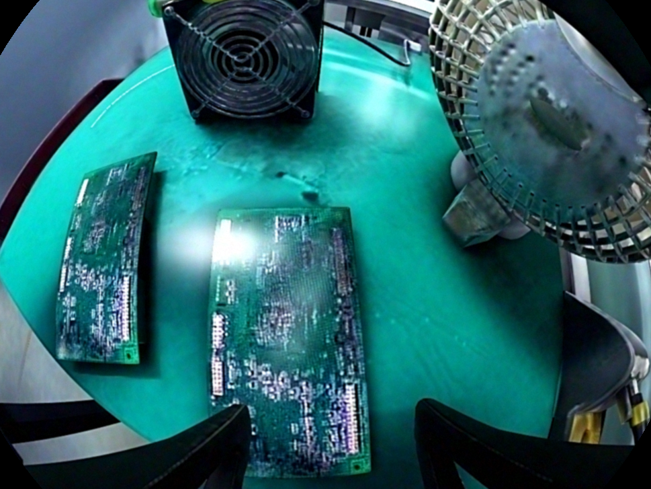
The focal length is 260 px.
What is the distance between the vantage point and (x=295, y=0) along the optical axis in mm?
118

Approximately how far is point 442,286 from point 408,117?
0.599 feet

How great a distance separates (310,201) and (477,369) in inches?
6.87

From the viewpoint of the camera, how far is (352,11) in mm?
924

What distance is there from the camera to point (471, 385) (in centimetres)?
14.1

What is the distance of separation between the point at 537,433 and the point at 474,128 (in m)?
0.236

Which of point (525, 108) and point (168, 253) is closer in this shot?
point (525, 108)

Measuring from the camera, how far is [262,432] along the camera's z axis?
0.351 ft

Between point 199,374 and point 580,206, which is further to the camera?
point 199,374

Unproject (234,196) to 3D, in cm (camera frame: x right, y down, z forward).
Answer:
(-6.8, -3.6, 18.2)

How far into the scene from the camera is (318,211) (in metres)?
0.163

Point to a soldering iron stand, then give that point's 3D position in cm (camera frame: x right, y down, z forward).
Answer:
[586,360], at (21.0, 9.4, 11.3)

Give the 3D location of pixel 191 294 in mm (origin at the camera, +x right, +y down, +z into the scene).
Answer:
(-87, 33, 150)

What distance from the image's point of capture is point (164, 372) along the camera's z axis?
0.126 meters

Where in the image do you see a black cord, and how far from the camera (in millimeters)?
(404, 64), 174 millimeters

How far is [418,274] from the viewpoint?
17.1 centimetres

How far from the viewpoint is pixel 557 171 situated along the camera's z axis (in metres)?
0.072

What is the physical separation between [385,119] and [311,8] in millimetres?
138

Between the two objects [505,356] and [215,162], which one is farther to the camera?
[215,162]

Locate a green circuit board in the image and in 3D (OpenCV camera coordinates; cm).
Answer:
(110, 208), at (-16.5, -2.7, 14.8)
